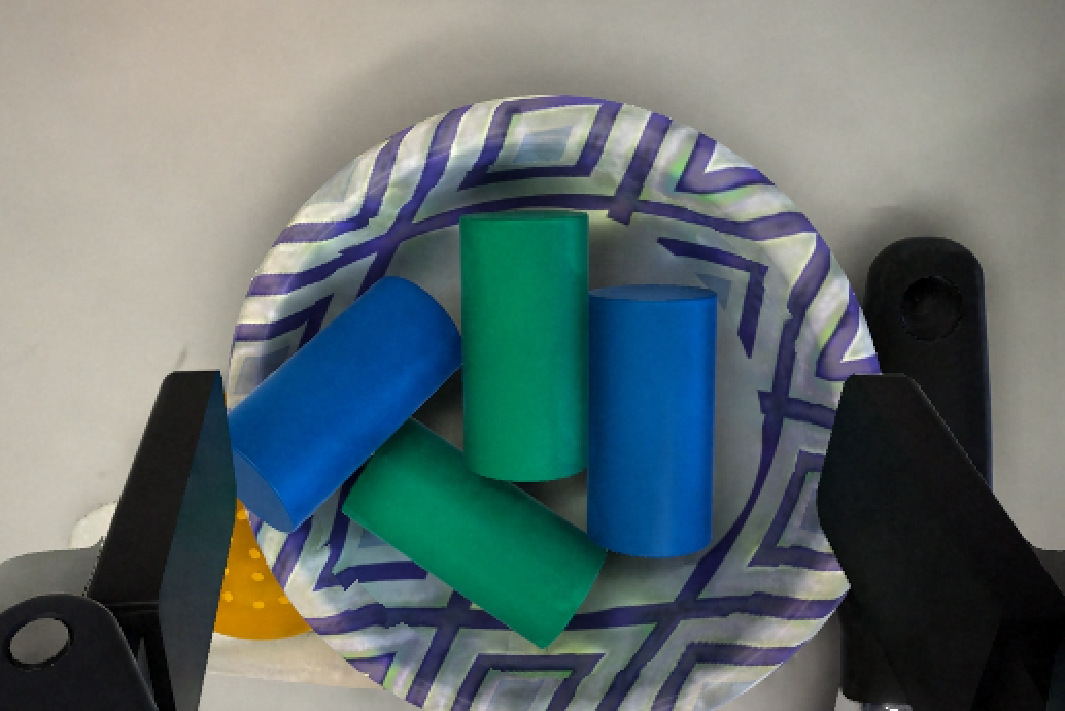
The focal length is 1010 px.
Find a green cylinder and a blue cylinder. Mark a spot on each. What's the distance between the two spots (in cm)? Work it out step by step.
Green cylinder: pixel (478, 530), depth: about 23.5 cm
Blue cylinder: pixel (639, 417), depth: about 22.4 cm
Gap in the image plane: about 4.4 cm
Depth gap = 23.5 - 22.4 = 1.1 cm
Distance = sqrt(gap in the image plane^2 + depth gap^2) = sqrt(4.4^2 + 1.1^2) = 4.5 cm
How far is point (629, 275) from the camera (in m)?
0.250
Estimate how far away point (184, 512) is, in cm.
9.6
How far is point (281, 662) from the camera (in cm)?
29.6
